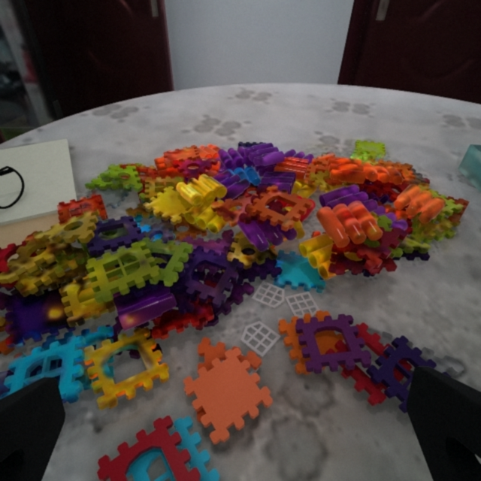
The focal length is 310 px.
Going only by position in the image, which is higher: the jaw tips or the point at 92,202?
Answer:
the point at 92,202
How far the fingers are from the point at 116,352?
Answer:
18.0 cm
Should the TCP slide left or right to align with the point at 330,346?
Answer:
right
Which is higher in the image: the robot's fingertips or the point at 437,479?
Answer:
the robot's fingertips
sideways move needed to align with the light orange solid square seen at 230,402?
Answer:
left by 0.5 cm
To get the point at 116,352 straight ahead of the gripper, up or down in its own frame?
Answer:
down
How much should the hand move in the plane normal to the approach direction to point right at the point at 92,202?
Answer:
left by 17.0 cm, then down by 1.7 cm
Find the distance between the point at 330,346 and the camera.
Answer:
24.0 cm
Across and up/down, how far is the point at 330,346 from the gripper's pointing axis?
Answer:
right by 7.1 cm, then down by 9.4 cm
